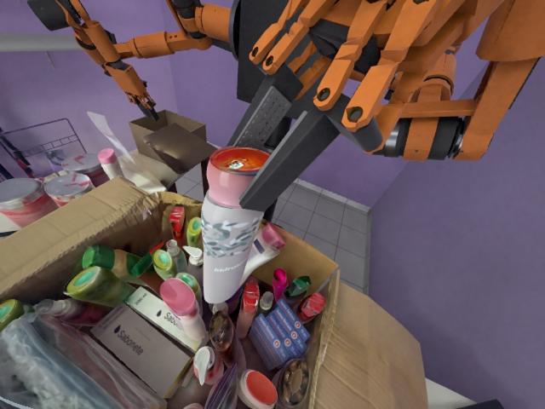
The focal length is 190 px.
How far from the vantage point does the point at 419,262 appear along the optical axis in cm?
116.4

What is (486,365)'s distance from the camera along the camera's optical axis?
641mm

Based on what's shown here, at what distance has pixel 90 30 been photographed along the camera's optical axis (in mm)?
501

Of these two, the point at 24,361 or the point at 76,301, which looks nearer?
the point at 24,361

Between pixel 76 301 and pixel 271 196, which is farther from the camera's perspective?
pixel 76 301

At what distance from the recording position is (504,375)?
589mm

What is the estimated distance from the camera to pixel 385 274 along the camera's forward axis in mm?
1465

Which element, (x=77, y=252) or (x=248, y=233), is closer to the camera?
(x=248, y=233)

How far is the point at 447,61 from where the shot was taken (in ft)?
1.147

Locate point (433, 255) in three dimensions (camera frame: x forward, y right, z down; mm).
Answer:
(1075, 911, 286)

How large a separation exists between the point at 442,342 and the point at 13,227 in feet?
5.159

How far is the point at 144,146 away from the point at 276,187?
917 mm

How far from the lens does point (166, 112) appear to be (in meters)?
0.899

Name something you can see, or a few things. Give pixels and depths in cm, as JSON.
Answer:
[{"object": "translucent crumpled packaging", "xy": [65, 339], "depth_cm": 26.5}, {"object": "brown patterned bottle", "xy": [295, 375], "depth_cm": 26.6}, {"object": "white carton", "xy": [155, 365], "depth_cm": 33.1}, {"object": "white bottle", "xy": [188, 316], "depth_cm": 25.6}, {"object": "cardboard box", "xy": [188, 141], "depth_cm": 72.8}]

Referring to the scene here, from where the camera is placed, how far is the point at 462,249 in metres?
0.914

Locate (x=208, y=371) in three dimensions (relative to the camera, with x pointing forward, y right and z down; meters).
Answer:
(0.284, -0.096, 0.248)

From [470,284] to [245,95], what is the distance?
117.9cm

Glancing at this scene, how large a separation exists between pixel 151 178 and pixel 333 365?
0.820 m
